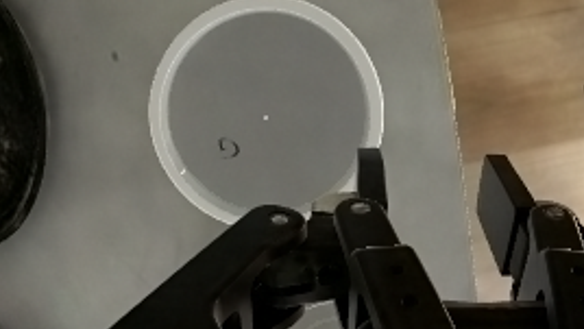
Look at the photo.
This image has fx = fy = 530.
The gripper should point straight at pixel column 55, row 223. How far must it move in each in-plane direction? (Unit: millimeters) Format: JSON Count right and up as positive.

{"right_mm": -202, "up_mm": -75}

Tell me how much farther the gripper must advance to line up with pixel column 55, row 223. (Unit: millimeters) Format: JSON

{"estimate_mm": 88}

